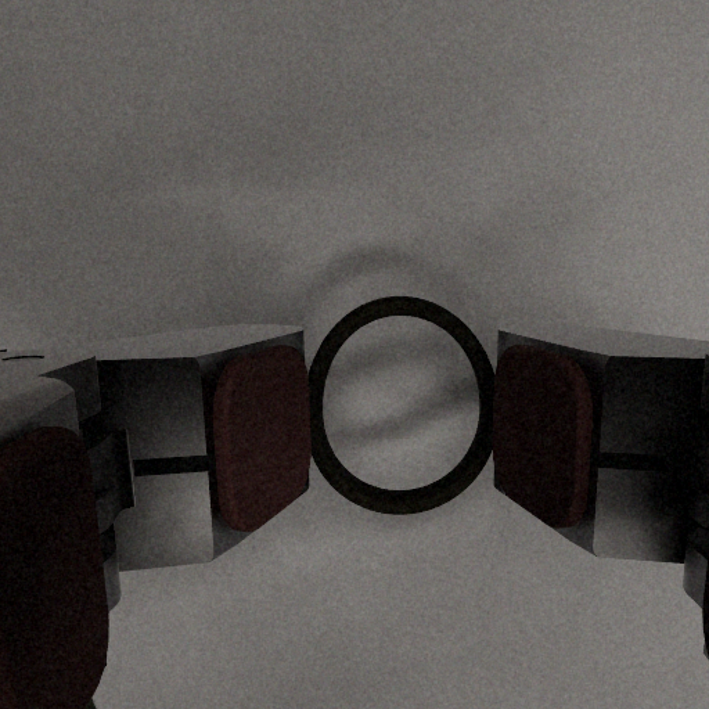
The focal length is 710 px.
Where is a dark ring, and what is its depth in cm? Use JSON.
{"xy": [411, 499], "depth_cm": 15.6}
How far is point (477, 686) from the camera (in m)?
0.20
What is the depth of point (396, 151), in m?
0.17
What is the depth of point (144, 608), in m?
0.19
